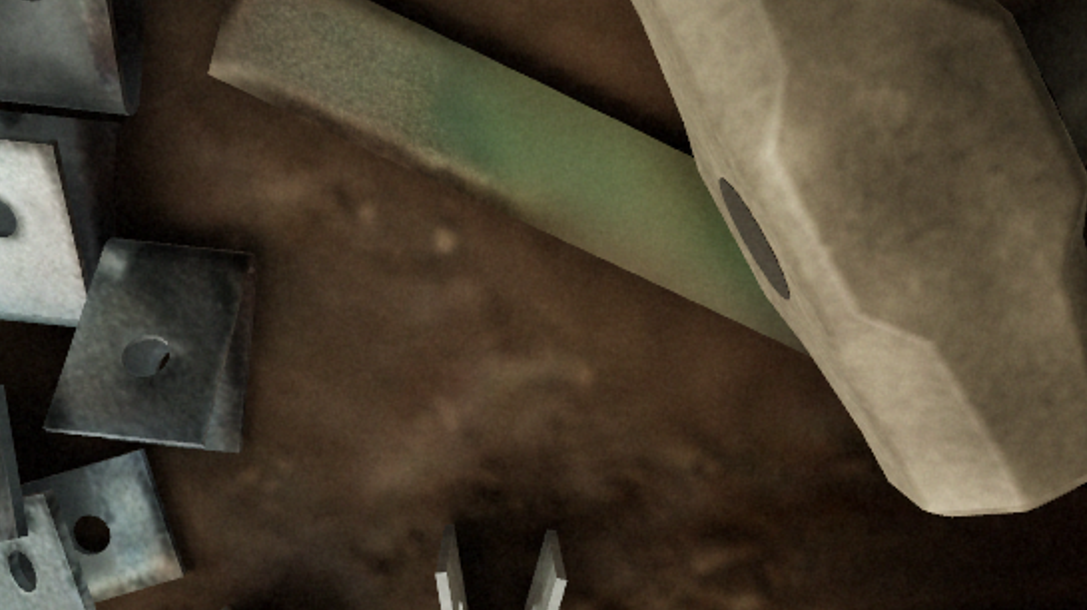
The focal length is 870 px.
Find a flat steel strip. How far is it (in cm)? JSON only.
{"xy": [563, 178], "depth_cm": 17.7}
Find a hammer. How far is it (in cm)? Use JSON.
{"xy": [930, 302], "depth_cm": 13.4}
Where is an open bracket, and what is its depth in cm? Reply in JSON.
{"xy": [58, 587], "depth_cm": 16.3}
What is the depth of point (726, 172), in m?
0.147
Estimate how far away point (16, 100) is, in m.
0.173
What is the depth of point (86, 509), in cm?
18.4
